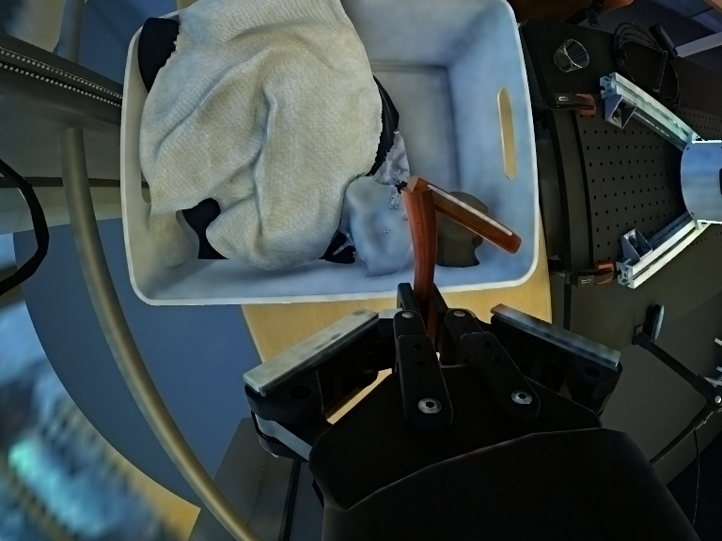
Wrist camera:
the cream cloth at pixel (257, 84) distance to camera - 0.226 meters
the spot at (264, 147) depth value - 0.236 meters
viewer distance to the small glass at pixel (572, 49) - 0.319 meters
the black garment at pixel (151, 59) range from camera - 0.206 meters
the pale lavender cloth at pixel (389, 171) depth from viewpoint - 0.353 meters
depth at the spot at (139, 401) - 0.257 meters
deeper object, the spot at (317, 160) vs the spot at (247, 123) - The spot at (317, 160)
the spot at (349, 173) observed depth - 0.313 meters
